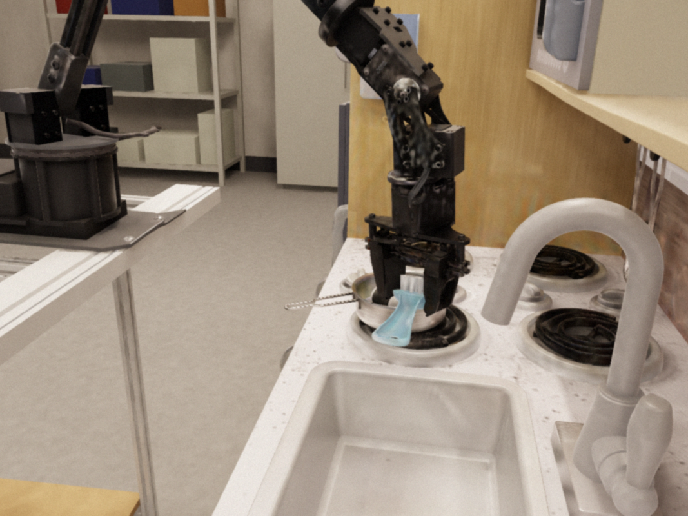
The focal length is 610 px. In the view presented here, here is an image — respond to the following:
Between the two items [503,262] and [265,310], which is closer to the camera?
[503,262]

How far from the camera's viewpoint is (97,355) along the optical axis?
69.68 inches

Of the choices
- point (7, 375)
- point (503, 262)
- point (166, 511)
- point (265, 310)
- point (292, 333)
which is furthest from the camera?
point (265, 310)

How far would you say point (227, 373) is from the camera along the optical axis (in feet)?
5.53

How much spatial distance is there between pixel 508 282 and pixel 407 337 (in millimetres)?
105

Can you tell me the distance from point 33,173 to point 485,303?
43.7cm

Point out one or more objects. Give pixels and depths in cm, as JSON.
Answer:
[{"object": "tap spout", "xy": [512, 271], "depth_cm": 35.5}, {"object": "tap lever", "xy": [645, 440], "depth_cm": 32.1}, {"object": "hanging round strainer", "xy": [655, 205], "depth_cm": 56.1}, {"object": "silver metal pot", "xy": [378, 312], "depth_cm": 56.0}, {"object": "microwave door", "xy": [566, 20], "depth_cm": 48.0}, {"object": "light blue brush", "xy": [405, 308], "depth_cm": 47.8}]

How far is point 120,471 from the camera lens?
1311 mm

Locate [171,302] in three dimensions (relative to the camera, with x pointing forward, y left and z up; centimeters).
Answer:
(211.5, 59.8, -15.4)

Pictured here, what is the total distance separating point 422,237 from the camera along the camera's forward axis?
0.46m

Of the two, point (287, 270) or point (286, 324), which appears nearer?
point (286, 324)

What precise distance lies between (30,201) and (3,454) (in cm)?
102.6

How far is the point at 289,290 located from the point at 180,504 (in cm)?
107.6

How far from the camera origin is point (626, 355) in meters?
0.36

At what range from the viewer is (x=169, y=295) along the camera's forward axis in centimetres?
216.5

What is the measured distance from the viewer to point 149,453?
3.186 ft

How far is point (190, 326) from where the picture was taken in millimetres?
1949

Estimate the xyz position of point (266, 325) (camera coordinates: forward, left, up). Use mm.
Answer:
(1961, 250, -218)
